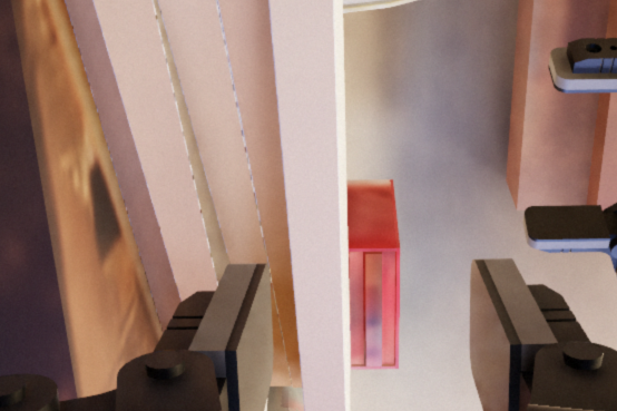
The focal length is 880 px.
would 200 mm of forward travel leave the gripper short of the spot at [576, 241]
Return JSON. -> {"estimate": true}
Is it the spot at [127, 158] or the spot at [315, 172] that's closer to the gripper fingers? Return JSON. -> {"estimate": "spot at [315, 172]"}
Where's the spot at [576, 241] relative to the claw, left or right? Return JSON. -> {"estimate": "right"}
